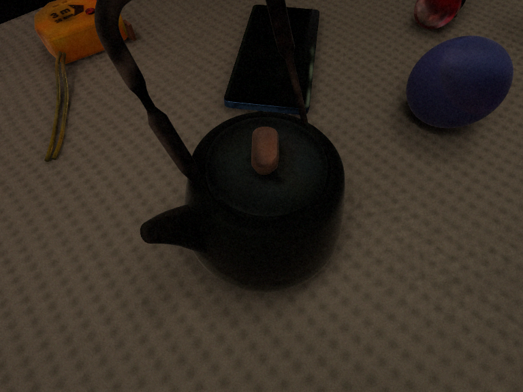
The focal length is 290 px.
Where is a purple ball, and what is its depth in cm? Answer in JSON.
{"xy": [451, 99], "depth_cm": 20.0}
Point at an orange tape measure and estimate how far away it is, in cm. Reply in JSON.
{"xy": [58, 35], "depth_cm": 27.3}
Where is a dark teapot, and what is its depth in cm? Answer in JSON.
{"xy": [250, 251], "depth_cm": 13.9}
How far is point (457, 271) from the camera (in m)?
0.18
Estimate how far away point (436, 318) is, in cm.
16.9
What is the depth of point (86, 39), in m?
0.29
